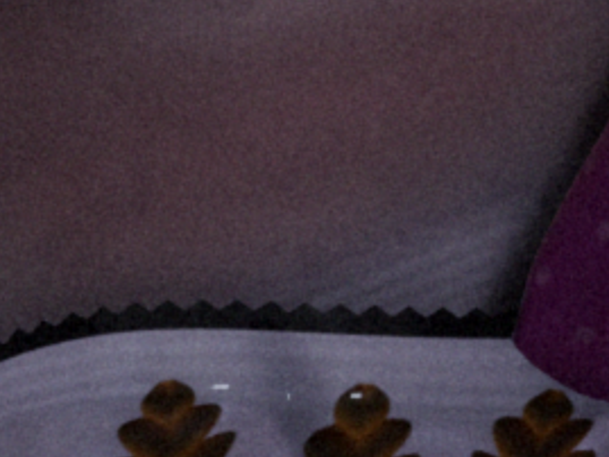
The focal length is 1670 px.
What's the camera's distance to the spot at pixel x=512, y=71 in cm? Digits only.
14.1
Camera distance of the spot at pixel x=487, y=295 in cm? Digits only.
15.2
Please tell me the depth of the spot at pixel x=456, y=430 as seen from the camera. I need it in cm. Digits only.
13.3
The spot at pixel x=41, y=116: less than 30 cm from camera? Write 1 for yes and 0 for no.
1
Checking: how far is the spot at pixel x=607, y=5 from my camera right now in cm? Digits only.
14.1
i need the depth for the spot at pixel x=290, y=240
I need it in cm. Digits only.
14.7
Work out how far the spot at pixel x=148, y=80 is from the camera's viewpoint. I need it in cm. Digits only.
13.8
